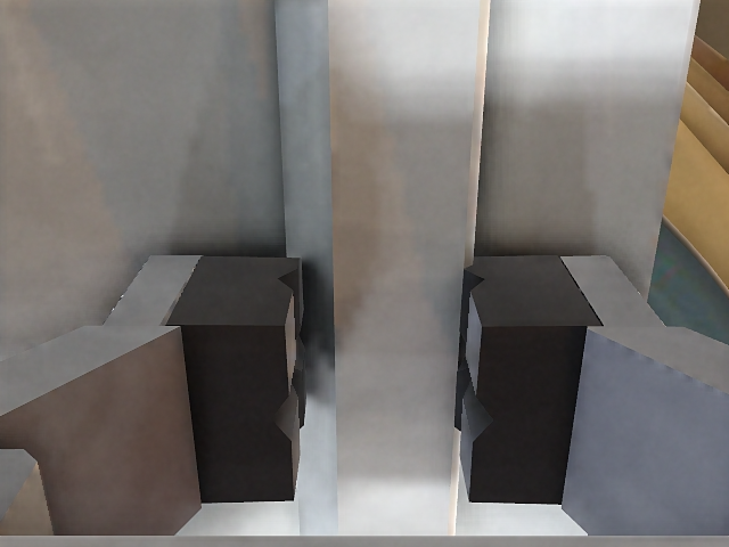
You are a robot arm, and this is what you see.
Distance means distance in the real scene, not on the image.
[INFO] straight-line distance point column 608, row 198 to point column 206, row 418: 4.3 centimeters
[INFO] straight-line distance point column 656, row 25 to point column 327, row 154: 3.2 centimeters
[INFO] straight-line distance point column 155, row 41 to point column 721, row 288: 16.1 centimeters
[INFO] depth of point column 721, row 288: 18.3 centimeters
